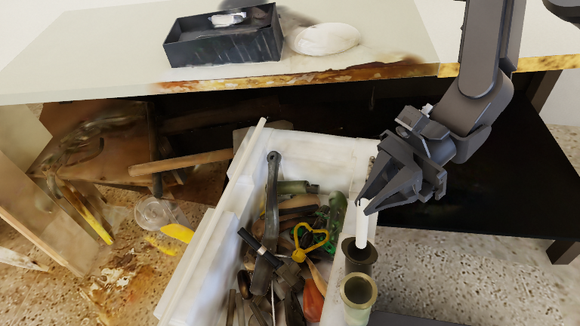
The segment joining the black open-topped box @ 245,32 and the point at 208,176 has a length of 1.124 m.
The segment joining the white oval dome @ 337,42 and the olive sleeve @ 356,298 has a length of 0.474 m.
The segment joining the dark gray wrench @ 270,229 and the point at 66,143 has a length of 0.950 m.
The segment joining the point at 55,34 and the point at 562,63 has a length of 1.148 m.
